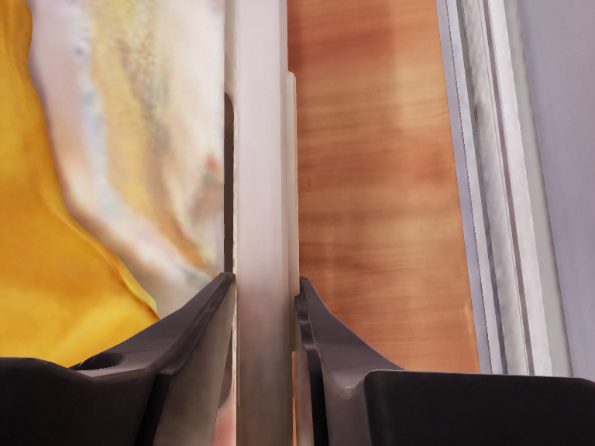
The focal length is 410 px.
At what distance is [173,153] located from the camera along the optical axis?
0.459ft

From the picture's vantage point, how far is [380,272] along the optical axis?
0.22 metres

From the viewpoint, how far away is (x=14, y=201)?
12.0cm

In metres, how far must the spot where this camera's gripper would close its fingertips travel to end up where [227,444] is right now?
0.09

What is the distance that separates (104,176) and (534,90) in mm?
287

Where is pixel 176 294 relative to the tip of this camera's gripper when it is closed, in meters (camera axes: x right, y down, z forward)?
(-0.035, 0.012, 0.021)

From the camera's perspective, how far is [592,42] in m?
0.22

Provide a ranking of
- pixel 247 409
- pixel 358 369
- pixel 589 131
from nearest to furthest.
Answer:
pixel 358 369 → pixel 247 409 → pixel 589 131

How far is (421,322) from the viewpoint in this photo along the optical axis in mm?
217

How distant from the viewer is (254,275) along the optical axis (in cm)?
12.2

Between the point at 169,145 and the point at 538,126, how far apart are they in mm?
264

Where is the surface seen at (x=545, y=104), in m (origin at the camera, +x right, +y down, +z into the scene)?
(0.167, -0.079, 0.276)

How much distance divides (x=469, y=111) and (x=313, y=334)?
0.21 meters

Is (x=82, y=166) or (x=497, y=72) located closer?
(x=82, y=166)

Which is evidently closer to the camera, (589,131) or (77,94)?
(77,94)

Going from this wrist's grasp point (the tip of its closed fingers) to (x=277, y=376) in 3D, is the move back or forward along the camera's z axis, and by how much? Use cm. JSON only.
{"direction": "back", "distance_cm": 2.3}

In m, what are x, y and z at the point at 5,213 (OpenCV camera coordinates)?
(-0.084, -0.003, 0.119)

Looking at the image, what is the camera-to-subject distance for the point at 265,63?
13.1 centimetres

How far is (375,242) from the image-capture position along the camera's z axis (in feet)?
0.74

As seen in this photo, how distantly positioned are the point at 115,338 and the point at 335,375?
0.09 meters

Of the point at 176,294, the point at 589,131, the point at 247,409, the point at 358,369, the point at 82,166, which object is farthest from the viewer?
the point at 589,131

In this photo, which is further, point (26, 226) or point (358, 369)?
point (26, 226)

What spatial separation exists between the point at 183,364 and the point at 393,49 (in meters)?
0.22

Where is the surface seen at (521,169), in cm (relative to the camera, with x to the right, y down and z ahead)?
(14.5, -3.5, 26.7)

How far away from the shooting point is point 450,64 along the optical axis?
0.821 ft

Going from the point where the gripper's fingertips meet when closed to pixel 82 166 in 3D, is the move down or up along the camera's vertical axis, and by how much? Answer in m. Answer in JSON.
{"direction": "up", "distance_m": 0.035}

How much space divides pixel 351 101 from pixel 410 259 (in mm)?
95
